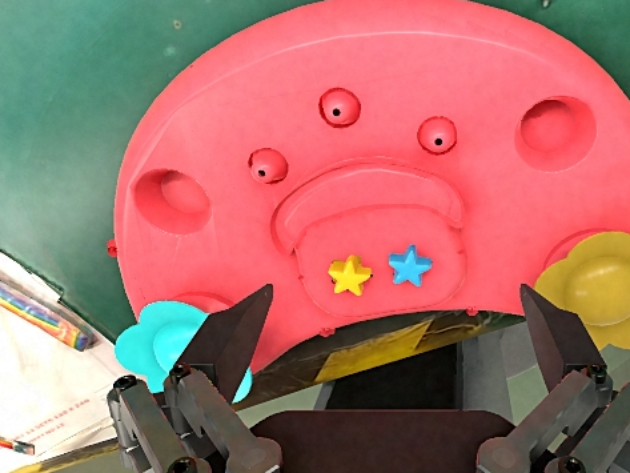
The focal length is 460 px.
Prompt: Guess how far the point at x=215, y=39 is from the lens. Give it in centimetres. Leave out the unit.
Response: 25

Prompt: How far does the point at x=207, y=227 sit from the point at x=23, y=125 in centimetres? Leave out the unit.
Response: 12

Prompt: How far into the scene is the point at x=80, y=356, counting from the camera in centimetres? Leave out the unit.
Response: 38

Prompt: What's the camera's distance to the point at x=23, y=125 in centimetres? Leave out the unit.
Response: 30

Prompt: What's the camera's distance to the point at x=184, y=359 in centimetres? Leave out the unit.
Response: 16

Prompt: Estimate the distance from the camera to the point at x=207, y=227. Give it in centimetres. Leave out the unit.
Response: 28

